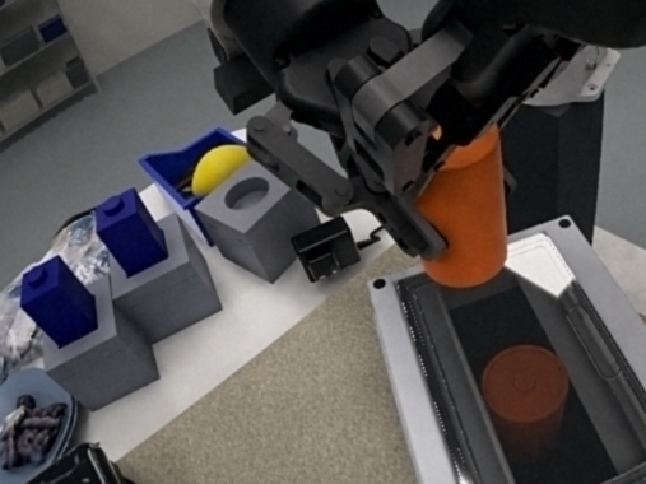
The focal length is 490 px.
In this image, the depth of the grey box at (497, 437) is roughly 22 centimetres.
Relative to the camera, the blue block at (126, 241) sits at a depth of 46 centimetres.
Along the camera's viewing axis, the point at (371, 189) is 22 centimetres out.
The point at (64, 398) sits 47 centimetres from the camera.
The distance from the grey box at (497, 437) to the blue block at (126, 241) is 38 centimetres.
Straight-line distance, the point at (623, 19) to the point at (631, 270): 126 centimetres.
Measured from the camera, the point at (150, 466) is 37 centimetres away.
